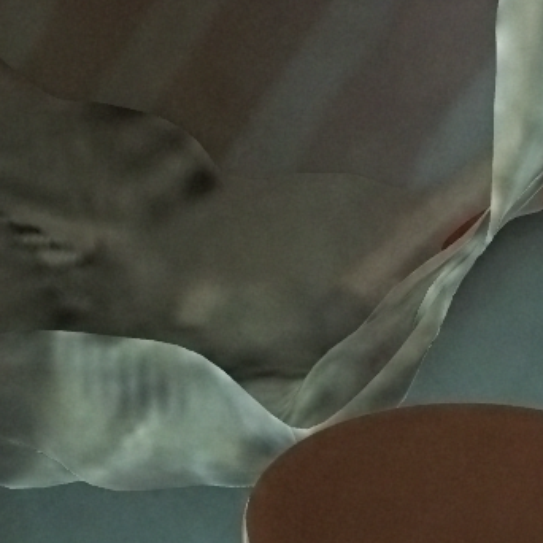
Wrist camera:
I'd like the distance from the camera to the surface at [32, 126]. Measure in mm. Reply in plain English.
Looks like 339 mm.
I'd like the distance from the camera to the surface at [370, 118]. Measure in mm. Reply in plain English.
Looks like 301 mm.
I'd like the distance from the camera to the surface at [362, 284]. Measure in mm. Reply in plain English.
Looks like 293 mm.
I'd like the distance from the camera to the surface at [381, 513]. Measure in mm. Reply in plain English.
Looks like 121 mm.
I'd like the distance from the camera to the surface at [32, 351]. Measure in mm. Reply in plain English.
Looks like 262 mm.
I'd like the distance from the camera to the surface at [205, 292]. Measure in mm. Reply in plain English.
Looks like 319 mm.
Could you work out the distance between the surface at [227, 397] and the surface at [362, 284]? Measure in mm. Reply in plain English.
Just about 62 mm.
